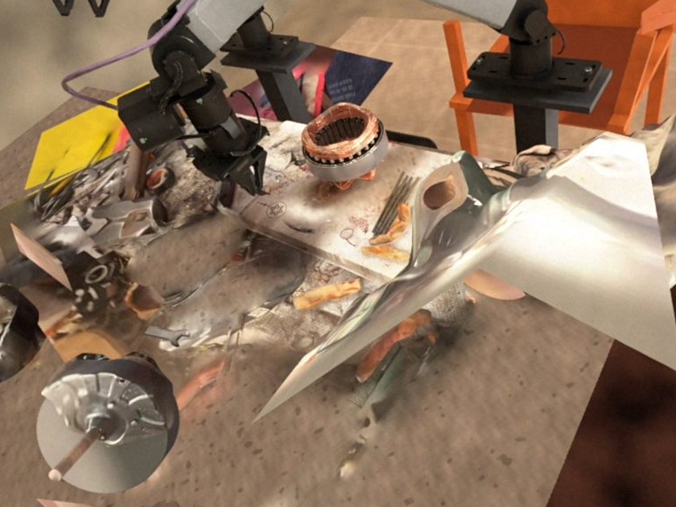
Find the real distance, not the image one, between the curved orange strip seen at (323, 294) and the point at (421, 300). (in metres)
Answer:
0.33
Find the real distance, not the image one, between the grey motor cover seen at (132, 424) and the point at (577, 80). (in metres)
Answer:
0.75
Find the real distance, not the image one, between the point at (659, 241) and the point at (594, 235). (in metres)
Answer:
0.04
Find the real distance, not the image one, between the point at (504, 276) and the point at (622, 183). (in metres)
Answer:
0.12
